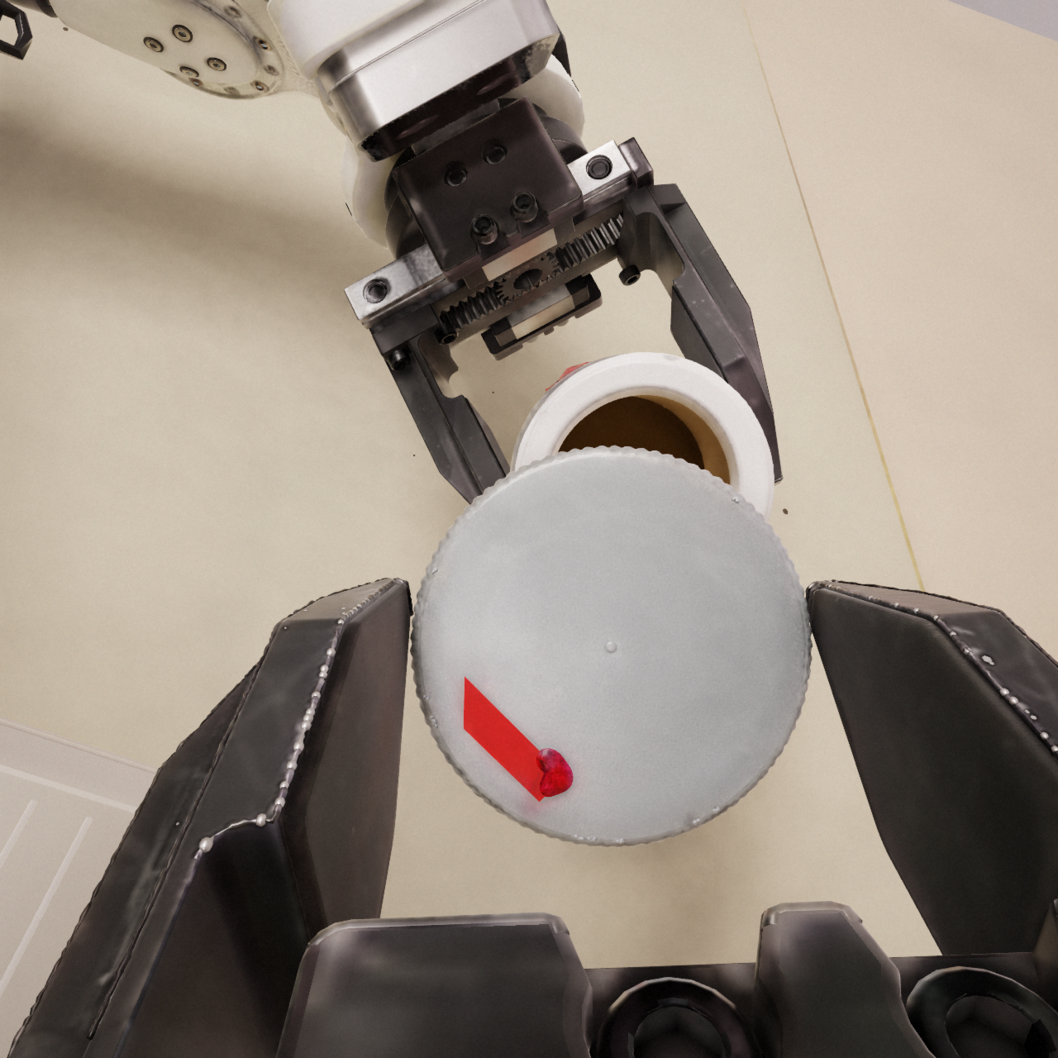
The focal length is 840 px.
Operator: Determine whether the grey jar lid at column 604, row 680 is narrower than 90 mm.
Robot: yes
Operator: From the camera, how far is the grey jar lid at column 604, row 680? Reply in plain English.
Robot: The distance between the camera and the grey jar lid at column 604, row 680 comes out to 104 mm.
